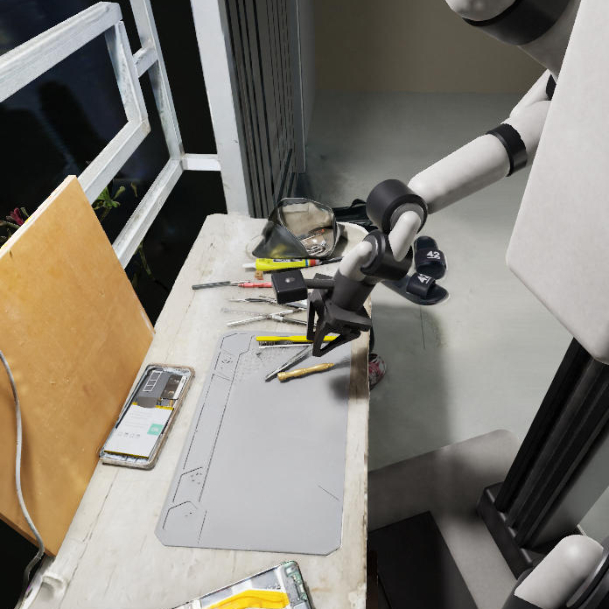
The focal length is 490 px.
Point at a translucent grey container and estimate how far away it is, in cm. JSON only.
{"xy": [278, 242], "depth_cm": 99.9}
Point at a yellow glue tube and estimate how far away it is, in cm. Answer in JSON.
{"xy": [279, 264], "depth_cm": 98.1}
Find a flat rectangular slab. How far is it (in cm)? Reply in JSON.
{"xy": [146, 429], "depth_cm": 71.5}
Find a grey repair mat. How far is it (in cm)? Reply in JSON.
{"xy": [237, 448], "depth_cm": 70.6}
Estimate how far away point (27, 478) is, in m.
0.559
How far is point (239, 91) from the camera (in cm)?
116.6
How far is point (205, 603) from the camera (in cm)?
54.0
